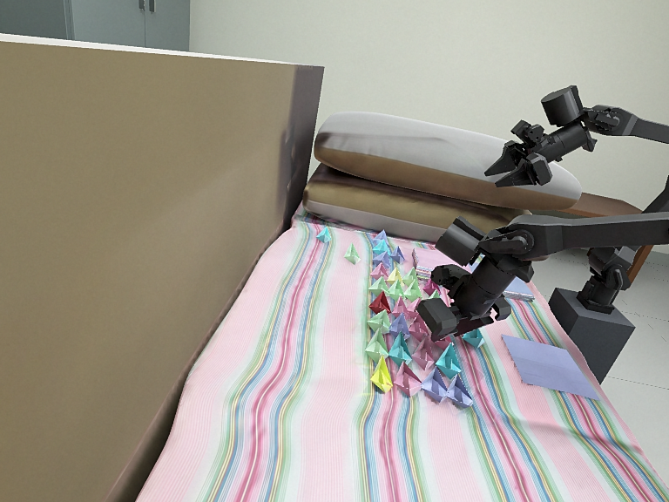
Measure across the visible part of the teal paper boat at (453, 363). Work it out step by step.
True size ~ 4.1 cm
Edge pixels: (443, 353), (460, 370)
Apparent size = sqrt((460 - 443)**2 + (370 - 353)**2) = 24 px
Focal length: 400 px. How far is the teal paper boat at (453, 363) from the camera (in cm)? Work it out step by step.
Distance from the camera = focal length * true size / apparent size = 400 * 4.1 / 24 = 68.3 cm
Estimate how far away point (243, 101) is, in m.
0.617
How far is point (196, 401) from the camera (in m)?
0.538
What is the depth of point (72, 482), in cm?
35.6
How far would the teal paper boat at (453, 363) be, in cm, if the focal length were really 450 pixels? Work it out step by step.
Distance from the camera = focal length * true size / apparent size = 450 * 4.1 / 24 = 76.9 cm
